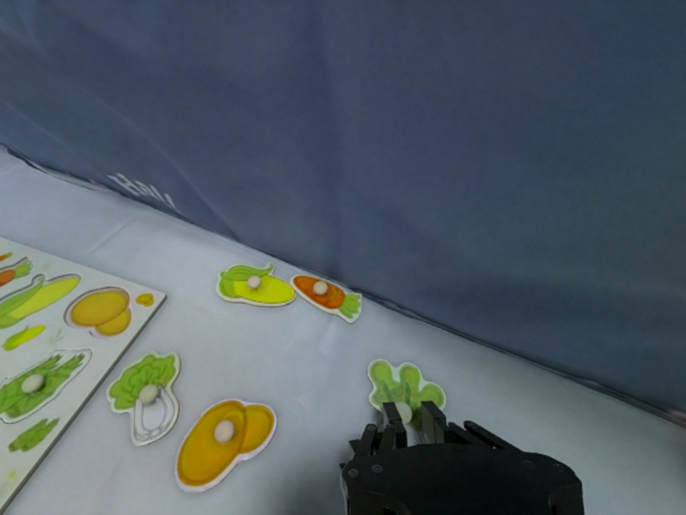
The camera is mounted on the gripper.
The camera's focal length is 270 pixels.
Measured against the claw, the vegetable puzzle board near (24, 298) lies left.
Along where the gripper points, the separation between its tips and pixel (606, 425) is 16 millimeters.
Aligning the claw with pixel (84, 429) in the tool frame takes 230 millimeters left and 23 millimeters down.
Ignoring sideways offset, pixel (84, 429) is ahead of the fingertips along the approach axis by 21 millimeters.
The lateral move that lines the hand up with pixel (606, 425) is 135 millimeters right.
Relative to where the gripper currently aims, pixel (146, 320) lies 215 millimeters left and 50 millimeters up.
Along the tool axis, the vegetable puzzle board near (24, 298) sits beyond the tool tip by 78 millimeters.
